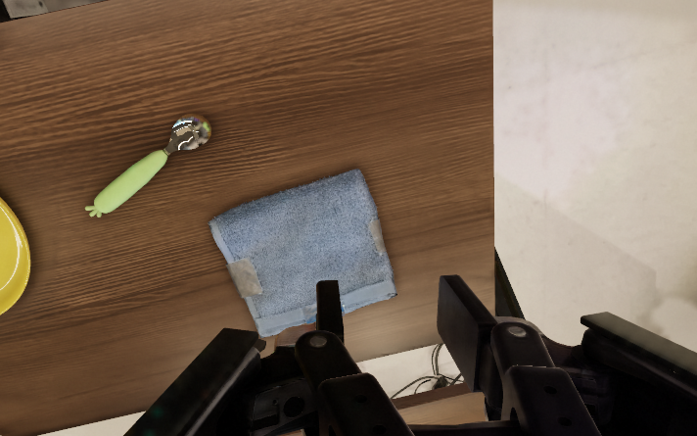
Between the green handled spoon seen at (129, 184) and the blue towel seen at (299, 237), the more distant from the lens is the blue towel.
The vector from pixel (68, 191) to the green handled spoon seen at (129, 184) has a length of 7 cm.
Looking at pixel (441, 374) and pixel (91, 209), what sits nearer the lens is pixel (91, 209).
Relative to the camera, pixel (419, 137) sits at a depth of 50 cm.
Relative to the camera, pixel (95, 66) sits at a depth of 42 cm.
The camera is separated from pixel (238, 147) by 47 cm.
